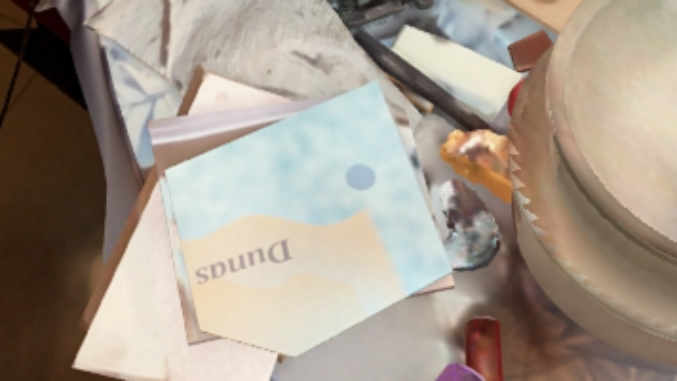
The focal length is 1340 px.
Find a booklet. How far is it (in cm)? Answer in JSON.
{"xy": [297, 223], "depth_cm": 87.5}
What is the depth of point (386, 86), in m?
0.964
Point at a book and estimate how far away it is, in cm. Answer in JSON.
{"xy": [189, 136], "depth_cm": 91.4}
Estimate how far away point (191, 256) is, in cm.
86.8
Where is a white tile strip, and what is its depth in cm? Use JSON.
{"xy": [440, 60], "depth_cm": 97.9}
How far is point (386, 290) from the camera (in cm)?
85.0
